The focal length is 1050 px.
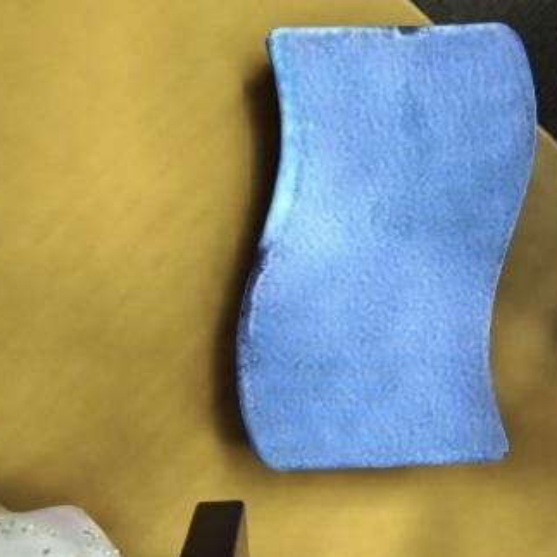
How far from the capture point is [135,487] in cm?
27.4

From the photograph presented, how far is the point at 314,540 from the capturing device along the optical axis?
0.888 ft

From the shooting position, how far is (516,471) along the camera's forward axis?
268 mm

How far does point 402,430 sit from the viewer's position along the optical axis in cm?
24.9

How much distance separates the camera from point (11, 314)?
277mm

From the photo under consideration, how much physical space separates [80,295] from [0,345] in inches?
0.95

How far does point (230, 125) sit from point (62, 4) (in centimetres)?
5.3

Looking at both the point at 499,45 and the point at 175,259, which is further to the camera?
the point at 175,259

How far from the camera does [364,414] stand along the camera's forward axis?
250 mm

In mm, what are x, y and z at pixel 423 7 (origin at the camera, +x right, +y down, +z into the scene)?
(140, -261, 1019)

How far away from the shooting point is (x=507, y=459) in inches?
10.57

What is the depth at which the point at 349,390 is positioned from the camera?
0.250 meters

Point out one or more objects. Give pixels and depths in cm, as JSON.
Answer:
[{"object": "blue sponge", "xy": [361, 176], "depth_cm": 25.2}]

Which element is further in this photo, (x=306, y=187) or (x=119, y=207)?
(x=119, y=207)

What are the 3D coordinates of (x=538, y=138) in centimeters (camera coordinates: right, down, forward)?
(6.8, -3.6, 27.0)

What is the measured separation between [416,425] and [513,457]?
3.6cm

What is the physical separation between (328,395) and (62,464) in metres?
0.075
